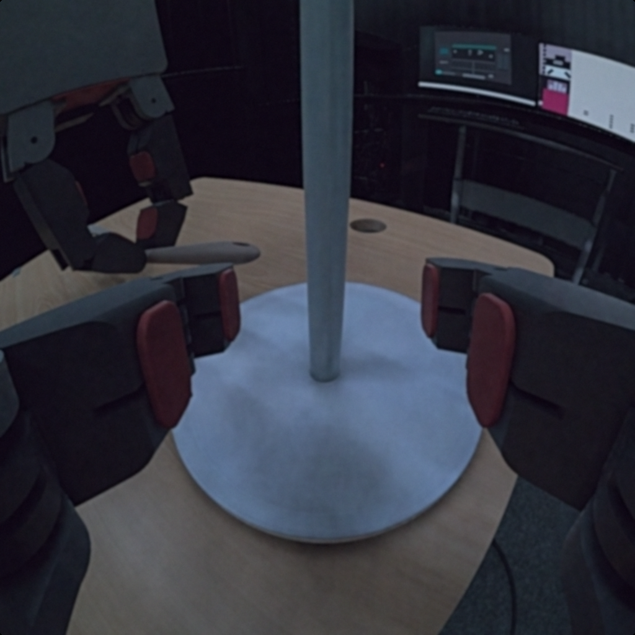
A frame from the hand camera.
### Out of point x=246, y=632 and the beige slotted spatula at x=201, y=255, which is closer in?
point x=246, y=632

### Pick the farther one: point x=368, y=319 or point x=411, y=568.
point x=368, y=319

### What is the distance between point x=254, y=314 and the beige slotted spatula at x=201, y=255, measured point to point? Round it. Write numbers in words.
seven centimetres

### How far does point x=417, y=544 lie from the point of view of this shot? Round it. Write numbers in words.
twelve centimetres

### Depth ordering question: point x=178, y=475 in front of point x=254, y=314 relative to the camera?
yes

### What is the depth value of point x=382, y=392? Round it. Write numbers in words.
eighteen centimetres

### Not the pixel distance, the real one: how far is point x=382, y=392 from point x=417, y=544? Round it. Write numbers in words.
nine centimetres

